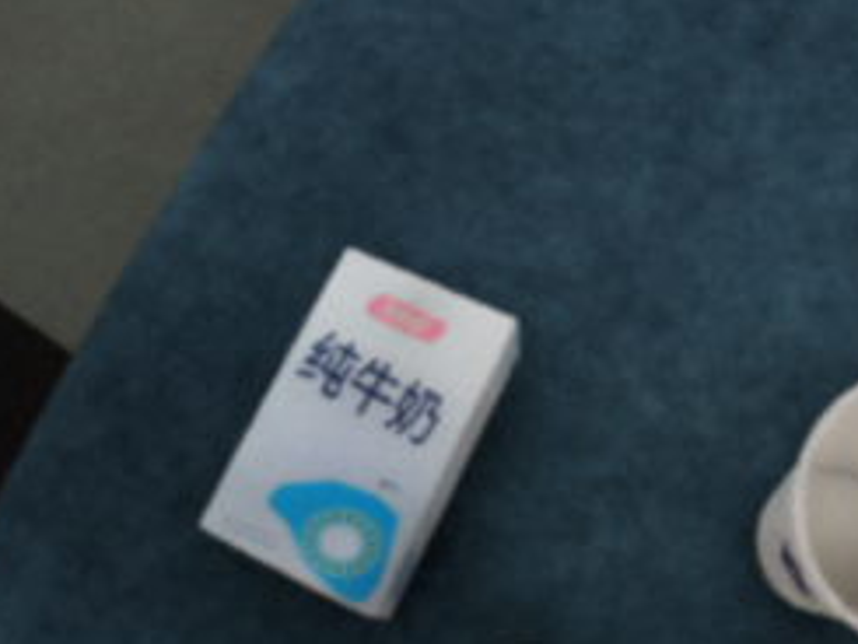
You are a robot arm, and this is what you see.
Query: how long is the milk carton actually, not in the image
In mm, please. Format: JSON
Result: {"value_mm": 105}
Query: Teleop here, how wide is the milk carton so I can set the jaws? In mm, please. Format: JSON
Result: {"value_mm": 69}
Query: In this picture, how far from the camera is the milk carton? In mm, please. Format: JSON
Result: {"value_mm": 287}
